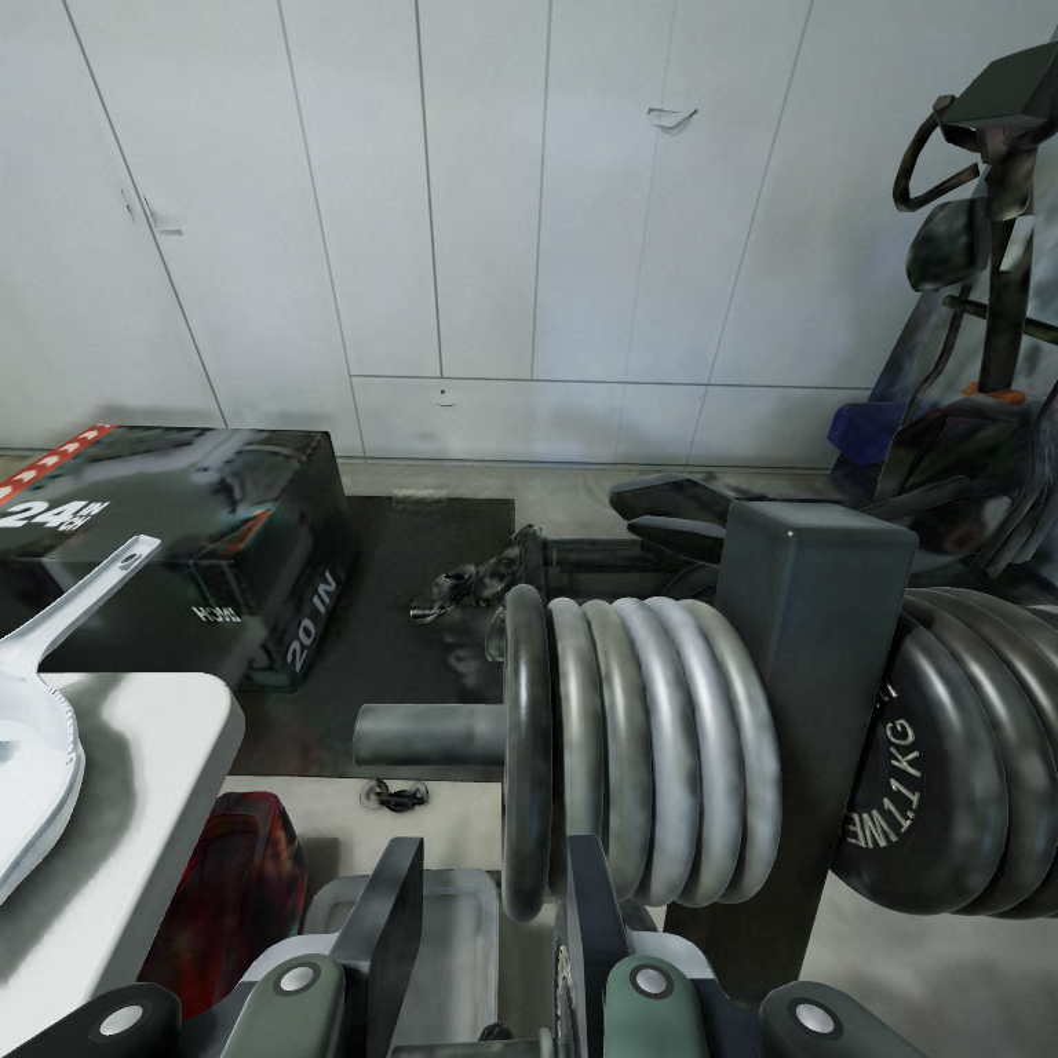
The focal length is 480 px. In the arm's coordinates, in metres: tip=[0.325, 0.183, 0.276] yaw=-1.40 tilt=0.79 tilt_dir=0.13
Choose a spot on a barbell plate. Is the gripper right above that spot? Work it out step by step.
Barbell plate: pixel (531, 863)
Going straight down, the gripper lands at: (493, 1044)
Error right in the image ≈ 0.009 m
Error up in the image ≈ 0.019 m
Image right, in the arm's axes = (cos(yaw), sin(yaw)) = (cos(-1.40), sin(-1.40)) = (0.170, -0.985)
Image up, in the arm's axes = (-sin(yaw), cos(yaw)) = (0.985, 0.170)
Move = error right × image right + error up × image up = 0.009 × (0.170, -0.985) + 0.019 × (0.985, 0.170) = (0.020, -0.006) m
Goal = tip + move = (0.325, 0.183) + (0.020, -0.006) = (0.345, 0.177) m
Length of the move = √(0.020² + (-0.006)²) = 0.021 m
Lined up (within 0.02 m)? 0.021 ≥ 0.02, so no
